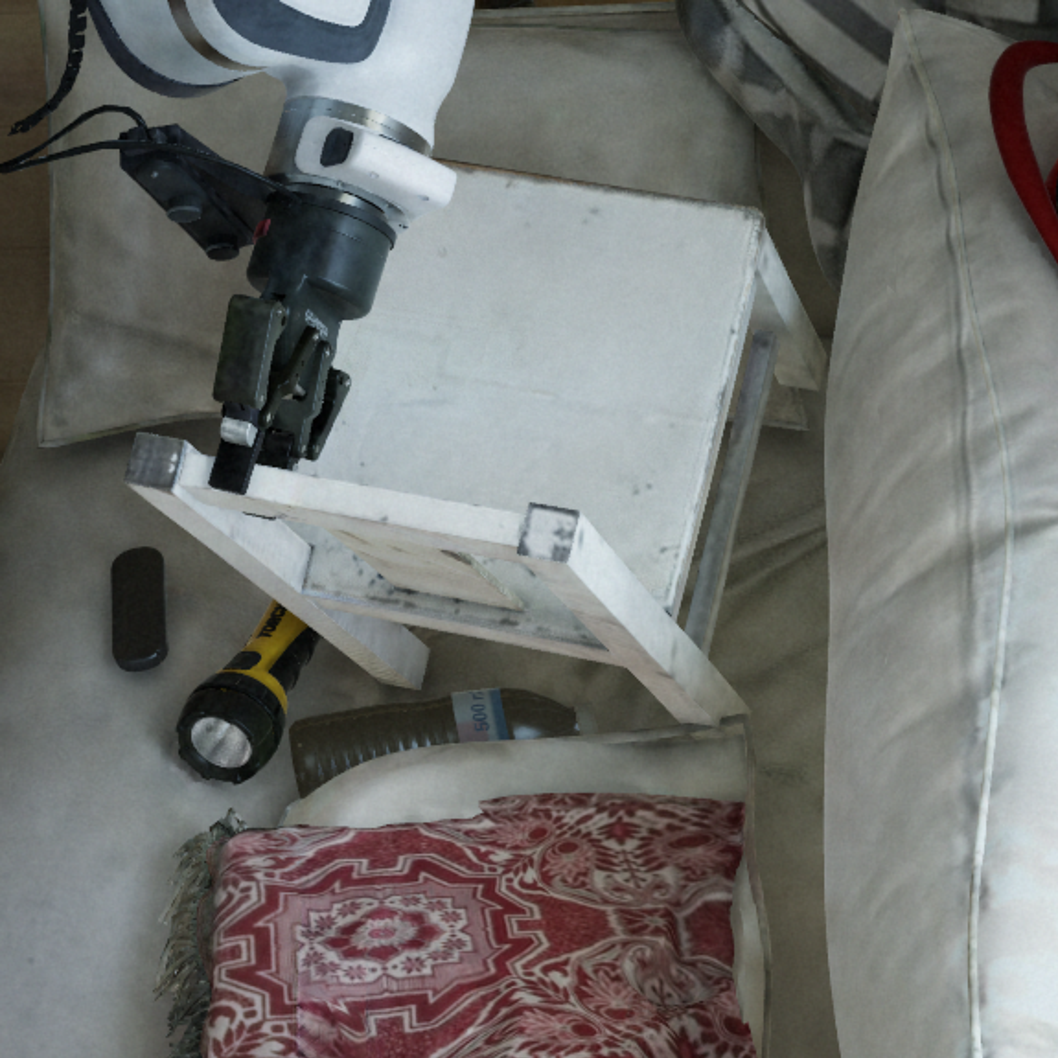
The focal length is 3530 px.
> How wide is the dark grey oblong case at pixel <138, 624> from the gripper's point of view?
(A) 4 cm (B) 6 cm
(A)
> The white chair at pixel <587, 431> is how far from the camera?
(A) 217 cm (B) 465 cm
(A)
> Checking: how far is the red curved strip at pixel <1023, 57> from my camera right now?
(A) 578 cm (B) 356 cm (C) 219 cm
(C)
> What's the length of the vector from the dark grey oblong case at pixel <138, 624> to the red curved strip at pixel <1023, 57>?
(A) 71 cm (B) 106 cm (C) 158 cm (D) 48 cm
(A)
